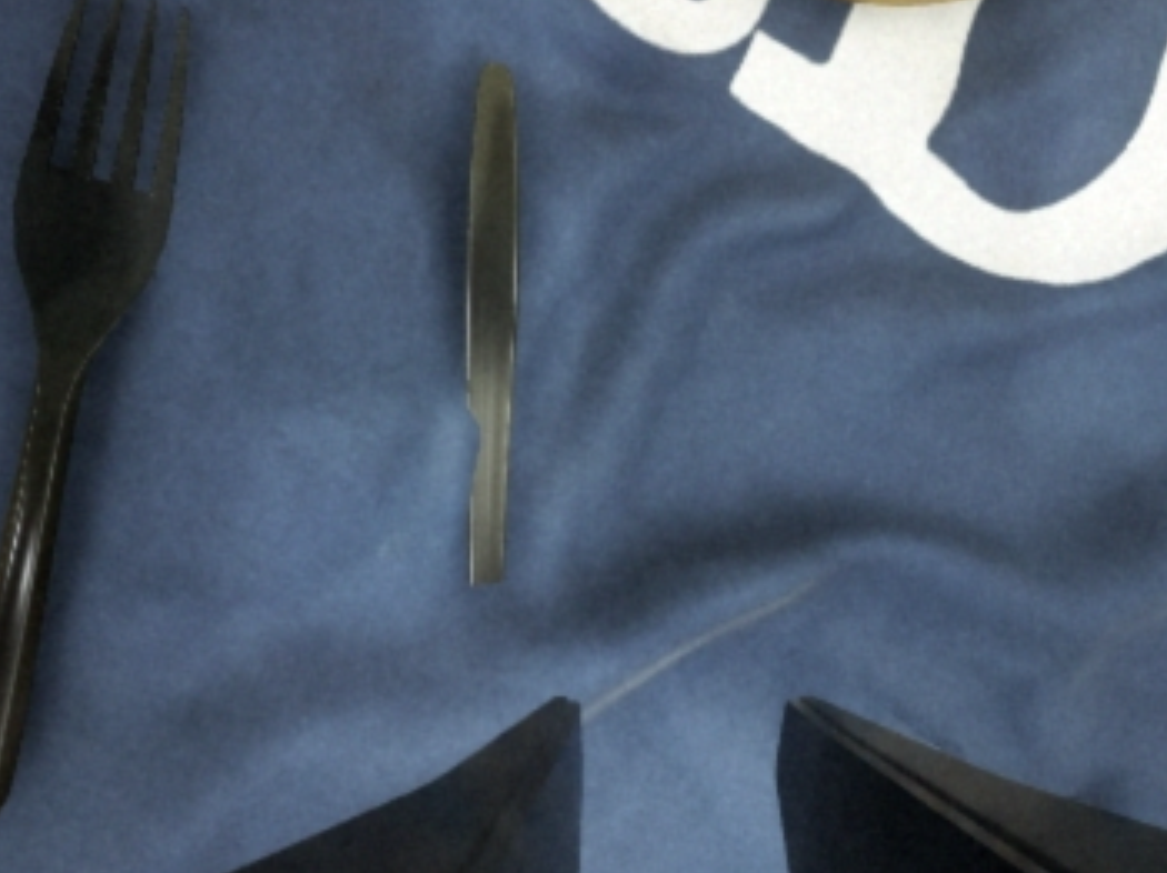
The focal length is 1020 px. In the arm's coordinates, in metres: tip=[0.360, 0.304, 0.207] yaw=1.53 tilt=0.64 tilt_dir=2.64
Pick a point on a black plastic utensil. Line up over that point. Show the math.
Black plastic utensil: pixel (505, 268)
Spot straight below the gripper: (477, 557)
Offset right in the picture ≈ 0.005 m
Offset up in the picture ≈ 0.055 m
Picture right, in the arm's axes = (cos(yaw), sin(yaw)) = (cos(1.53), sin(1.53)) = (0.041, 0.999)
Picture up, in the arm's axes = (-sin(yaw), cos(yaw)) = (-0.999, 0.041)
Move = offset right · picture right + offset up · picture up = 0.005 · (0.041, 0.999) + 0.055 · (-0.999, 0.041) = (-0.055, 0.007) m
New position = tip + move = (0.360, 0.304) + (-0.055, 0.007) = (0.305, 0.311) m
Distance to move = √((-0.055)² + 0.007²) = 0.055 m
Lined up before the move (within 0.02 m)? 0.055 ≥ 0.02, so no
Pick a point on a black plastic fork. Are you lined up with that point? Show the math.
Black plastic fork: pixel (95, 278)
Spot straight below the gripper: (477, 557)
Offset right in the picture ≈ -0.065 m
Offset up in the picture ≈ 0.052 m
Picture right, in the arm's axes = (cos(yaw), sin(yaw)) = (cos(1.53), sin(1.53)) = (0.041, 0.999)
Picture up, in the arm's axes = (-sin(yaw), cos(yaw)) = (-0.999, 0.041)
Move = offset right · picture right + offset up · picture up = -0.065 · (0.041, 0.999) + 0.052 · (-0.999, 0.041) = (-0.055, -0.063) m
New position = tip + move = (0.360, 0.304) + (-0.055, -0.063) = (0.305, 0.241) m
Distance to move = √((-0.055)² + (-0.063)²) = 0.084 m
Lined up (within 0.02 m)? 0.084 ≥ 0.02, so no
